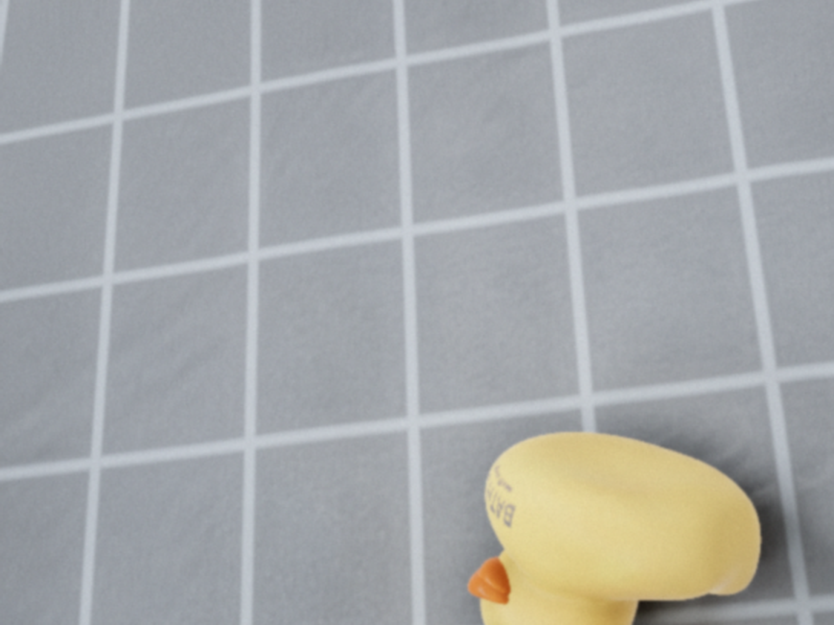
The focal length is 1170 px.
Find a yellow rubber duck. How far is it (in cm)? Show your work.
Pixel: (574, 575)
Opposite edges: (481, 597), (715, 470)
Span in pixels = √((715 − 481)² + (597 − 470)²) = 266 px
Physical span ≈ 4.9 cm
Depth = focal length × physical span / span in pixels = 1170 × 4.9 / 266 = 21.6 cm
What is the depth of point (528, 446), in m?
0.217
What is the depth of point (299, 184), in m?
0.287
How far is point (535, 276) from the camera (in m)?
0.265
